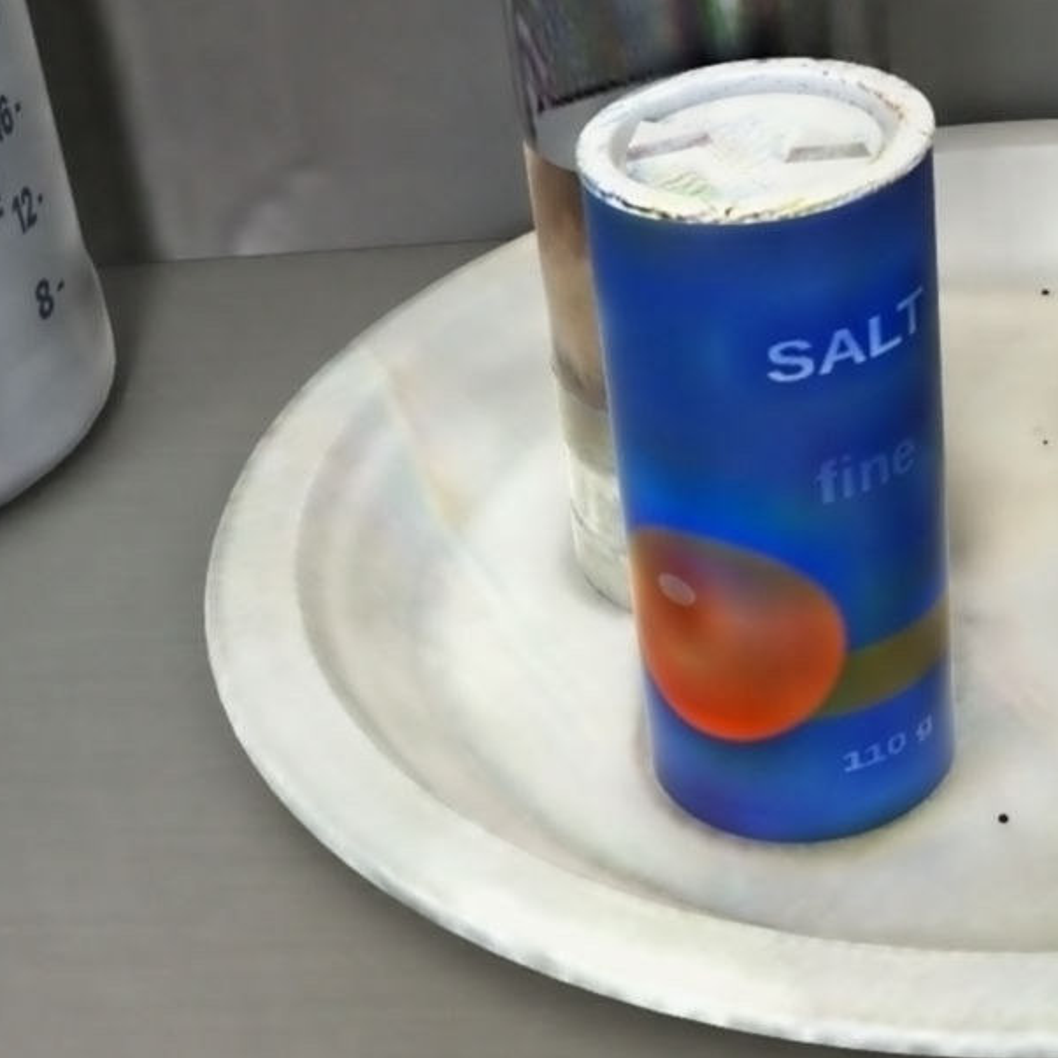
The real-world width of the blue salt shaker at 827,369 is close to 3.9 cm.
The true length of the blue salt shaker at 827,369, not its pixel size, is 9.6 cm.
The distance from the camera to the blue salt shaker at 827,369 is 29.3 cm.
